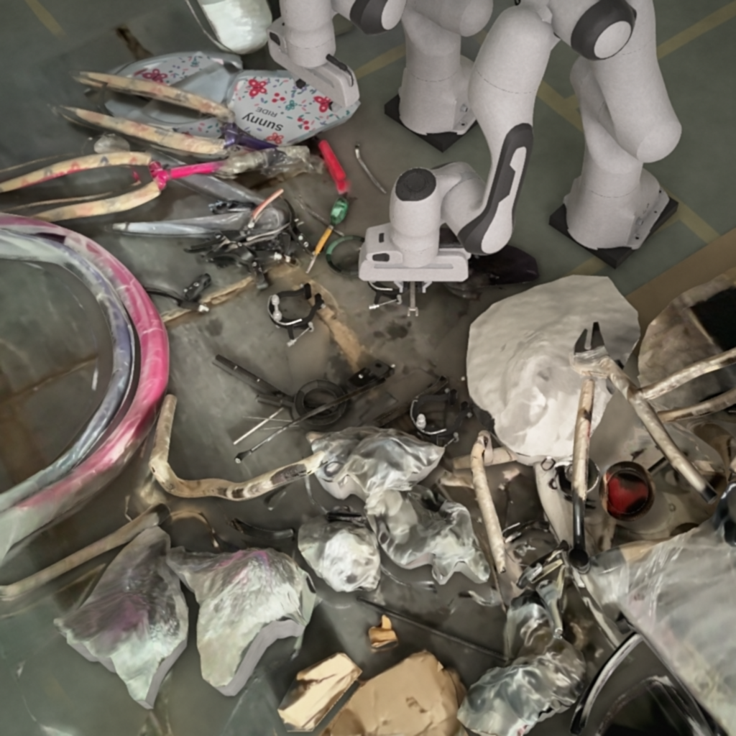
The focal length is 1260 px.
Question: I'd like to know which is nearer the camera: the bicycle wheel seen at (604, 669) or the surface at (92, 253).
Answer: The bicycle wheel seen at (604, 669).

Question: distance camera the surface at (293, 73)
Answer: 2.33m.

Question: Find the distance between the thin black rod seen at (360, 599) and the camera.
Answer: 2.13m.

